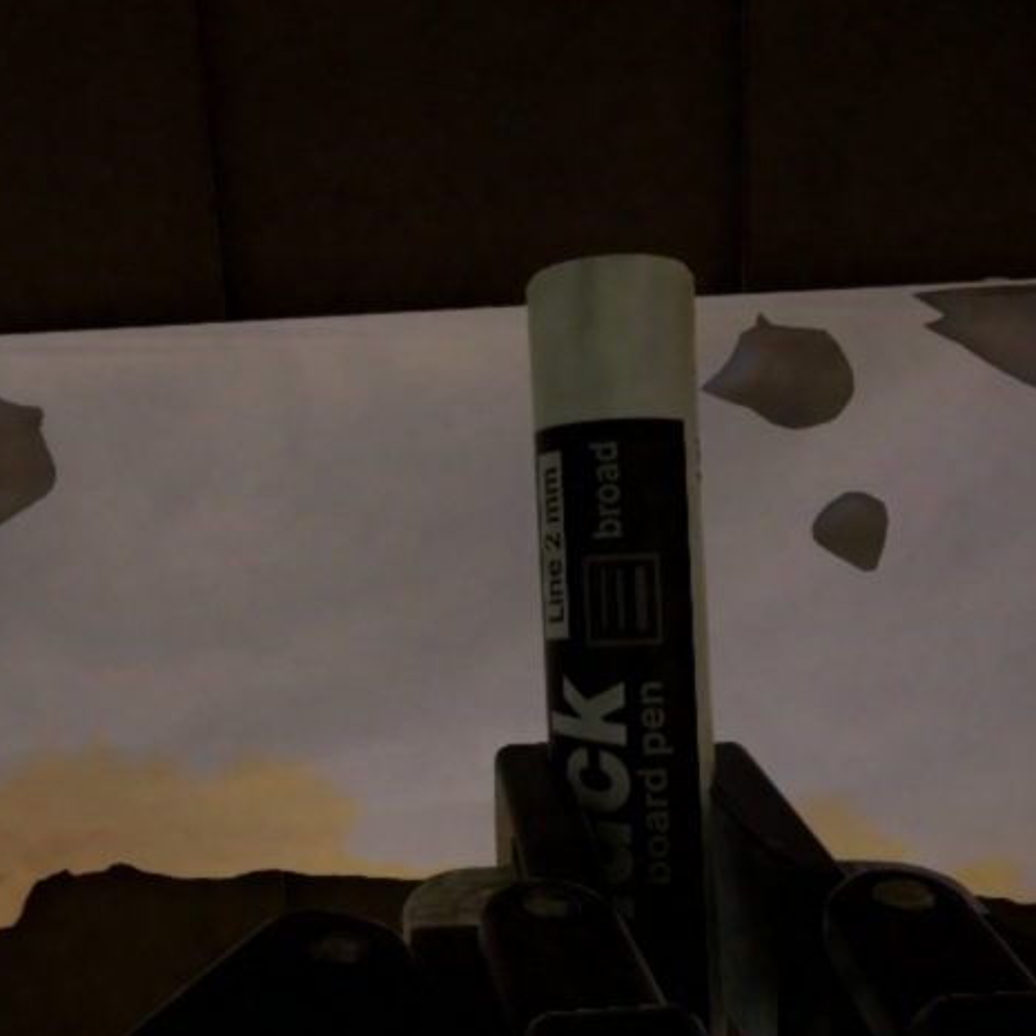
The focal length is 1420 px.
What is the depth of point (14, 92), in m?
0.256
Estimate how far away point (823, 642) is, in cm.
25.9
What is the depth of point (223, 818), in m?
0.279
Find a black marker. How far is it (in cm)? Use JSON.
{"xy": [595, 591], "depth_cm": 14.8}
